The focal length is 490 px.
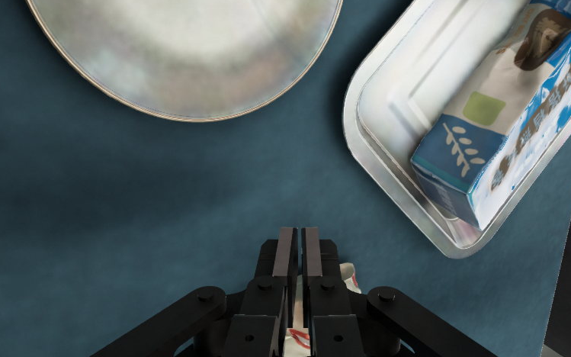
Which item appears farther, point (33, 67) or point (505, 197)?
point (505, 197)

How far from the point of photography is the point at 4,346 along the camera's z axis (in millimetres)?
222

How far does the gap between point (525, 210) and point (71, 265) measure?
336 millimetres

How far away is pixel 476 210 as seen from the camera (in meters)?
0.274

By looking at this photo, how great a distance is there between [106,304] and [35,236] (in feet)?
0.160

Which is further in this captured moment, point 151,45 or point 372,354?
point 151,45

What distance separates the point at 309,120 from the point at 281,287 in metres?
0.121

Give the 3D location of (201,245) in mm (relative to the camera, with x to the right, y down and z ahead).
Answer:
(-43, 34, 253)

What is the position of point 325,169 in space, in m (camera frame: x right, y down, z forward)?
(0.023, -0.005, 0.276)

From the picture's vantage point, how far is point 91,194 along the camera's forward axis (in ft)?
0.714

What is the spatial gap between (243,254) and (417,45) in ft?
0.500

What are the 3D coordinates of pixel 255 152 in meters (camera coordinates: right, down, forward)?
(-0.015, -0.013, 0.250)

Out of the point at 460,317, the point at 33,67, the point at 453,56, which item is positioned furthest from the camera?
the point at 460,317

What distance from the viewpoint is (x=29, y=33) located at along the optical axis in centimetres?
18.7

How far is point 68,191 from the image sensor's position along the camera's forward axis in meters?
0.213

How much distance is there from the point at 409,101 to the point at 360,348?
0.630 ft

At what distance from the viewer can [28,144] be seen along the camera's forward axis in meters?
0.199

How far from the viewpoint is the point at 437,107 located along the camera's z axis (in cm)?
29.9

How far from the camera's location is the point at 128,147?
21.9cm

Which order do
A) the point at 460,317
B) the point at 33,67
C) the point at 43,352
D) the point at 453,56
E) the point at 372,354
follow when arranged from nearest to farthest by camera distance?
the point at 372,354
the point at 33,67
the point at 43,352
the point at 453,56
the point at 460,317

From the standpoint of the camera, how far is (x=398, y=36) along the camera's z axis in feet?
0.816

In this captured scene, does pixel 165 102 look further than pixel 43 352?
No

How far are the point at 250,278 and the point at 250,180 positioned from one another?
59 mm
